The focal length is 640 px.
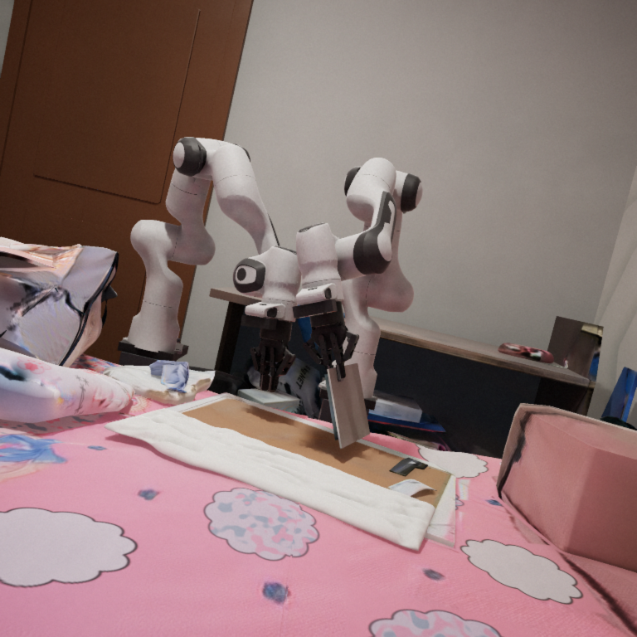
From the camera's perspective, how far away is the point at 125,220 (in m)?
2.82

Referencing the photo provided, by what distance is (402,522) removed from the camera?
105.4 cm

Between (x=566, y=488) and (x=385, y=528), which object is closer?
(x=385, y=528)

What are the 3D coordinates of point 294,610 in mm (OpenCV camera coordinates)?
(-28, 338, 739)

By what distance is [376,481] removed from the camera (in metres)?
1.29

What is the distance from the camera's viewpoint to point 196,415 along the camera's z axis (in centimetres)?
142.6

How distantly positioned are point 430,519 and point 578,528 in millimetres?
257

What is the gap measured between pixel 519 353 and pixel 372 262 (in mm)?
1217

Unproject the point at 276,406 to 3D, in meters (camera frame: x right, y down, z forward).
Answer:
(-0.154, 0.322, 2.345)

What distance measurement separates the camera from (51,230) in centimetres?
282.2

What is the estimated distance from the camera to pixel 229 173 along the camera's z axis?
161.7 cm

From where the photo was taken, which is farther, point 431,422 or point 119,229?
point 119,229

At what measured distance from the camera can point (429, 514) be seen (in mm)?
1138

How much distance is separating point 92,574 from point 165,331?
1279mm

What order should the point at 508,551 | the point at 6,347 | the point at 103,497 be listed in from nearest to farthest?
the point at 103,497
the point at 508,551
the point at 6,347

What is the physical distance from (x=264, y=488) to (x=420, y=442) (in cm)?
133.3

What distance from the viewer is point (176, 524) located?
2.899 feet
